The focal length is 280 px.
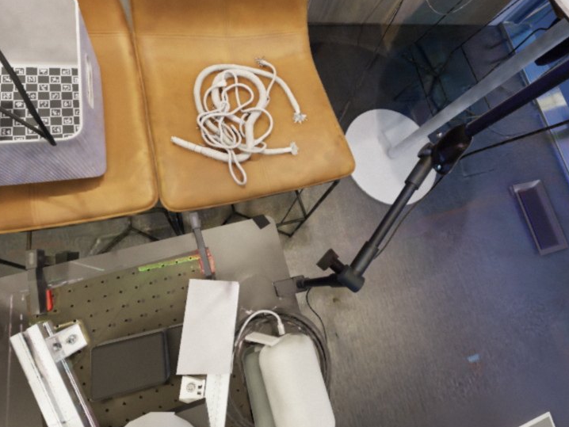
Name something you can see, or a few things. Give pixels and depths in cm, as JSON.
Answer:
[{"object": "thick white rope", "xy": [188, 145], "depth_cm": 59.6}, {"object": "white rounded box", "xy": [276, 385], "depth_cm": 44.4}, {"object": "white plastic storage bin", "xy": [8, 10], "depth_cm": 48.8}, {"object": "dark case", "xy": [114, 361], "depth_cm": 43.0}, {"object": "tan chair", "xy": [216, 26], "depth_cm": 68.1}]

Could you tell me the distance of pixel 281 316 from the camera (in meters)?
0.555

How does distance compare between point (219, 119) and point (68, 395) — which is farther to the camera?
point (219, 119)

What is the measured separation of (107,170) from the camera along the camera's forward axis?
0.568 meters

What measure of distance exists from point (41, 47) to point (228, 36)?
388 millimetres

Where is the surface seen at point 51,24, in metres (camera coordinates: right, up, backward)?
(-0.434, 0.353, -0.525)

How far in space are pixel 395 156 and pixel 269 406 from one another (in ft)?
4.666

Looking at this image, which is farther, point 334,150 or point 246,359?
point 334,150

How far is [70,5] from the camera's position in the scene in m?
0.499

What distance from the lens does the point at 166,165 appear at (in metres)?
0.577

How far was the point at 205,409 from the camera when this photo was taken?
0.438 metres

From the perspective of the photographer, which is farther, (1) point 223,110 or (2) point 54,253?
(1) point 223,110

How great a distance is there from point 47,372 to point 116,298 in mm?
131

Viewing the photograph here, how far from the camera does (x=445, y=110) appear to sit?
3.928 feet

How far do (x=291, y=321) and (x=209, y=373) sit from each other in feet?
0.550

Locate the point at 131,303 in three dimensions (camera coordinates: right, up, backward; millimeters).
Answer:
(-271, -159, -506)

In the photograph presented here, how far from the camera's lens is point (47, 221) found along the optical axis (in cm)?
54.4

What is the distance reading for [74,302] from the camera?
1.599ft
